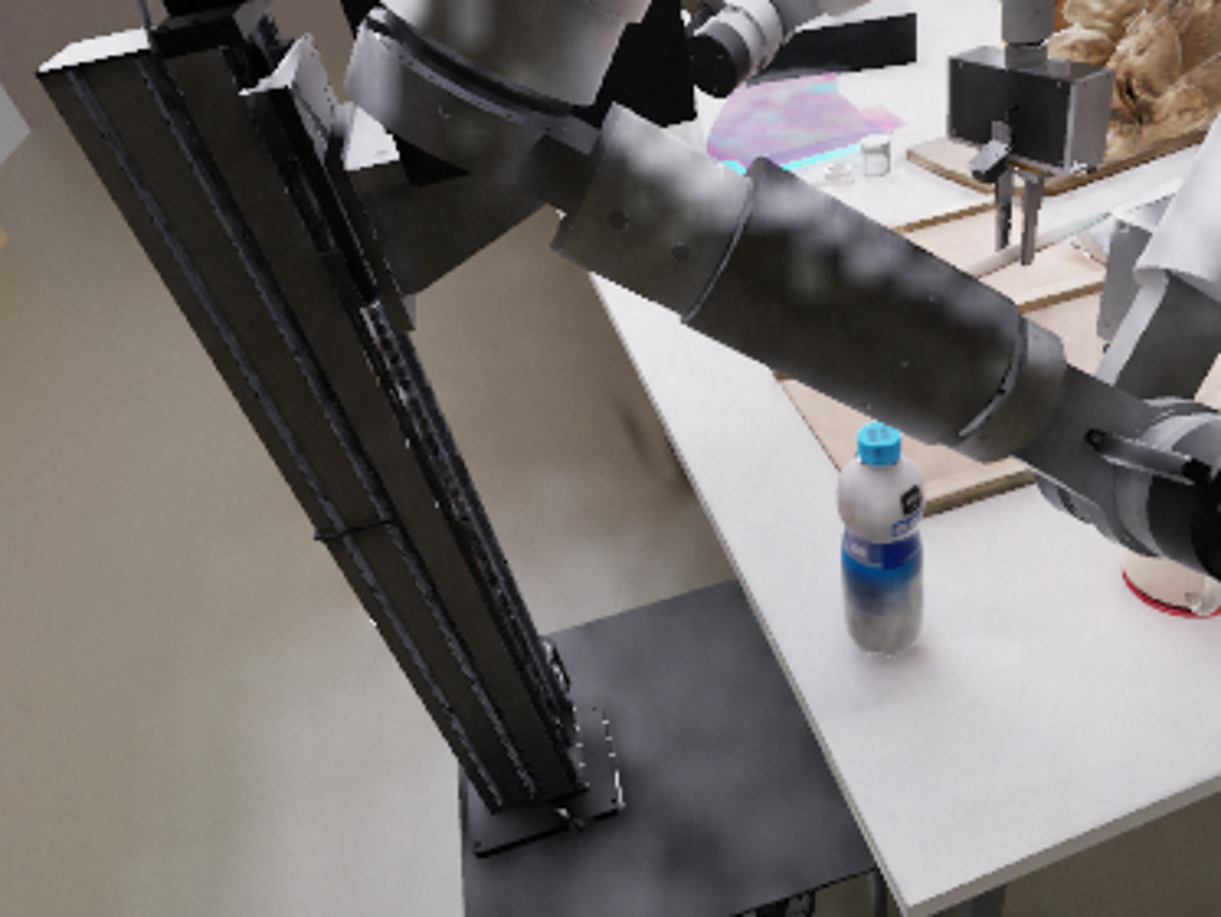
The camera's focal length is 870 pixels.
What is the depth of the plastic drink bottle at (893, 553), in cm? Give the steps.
True size ≈ 5.9 cm
Edge pixels: (841, 553), (923, 553)
Size in pixels = 923 - 841 = 82 px
Depth = focal length × true size / size in pixels = 870 × 5.9 / 82 = 62.6 cm
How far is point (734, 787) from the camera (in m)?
1.095
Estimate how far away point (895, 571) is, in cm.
63.9
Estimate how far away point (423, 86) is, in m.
0.260
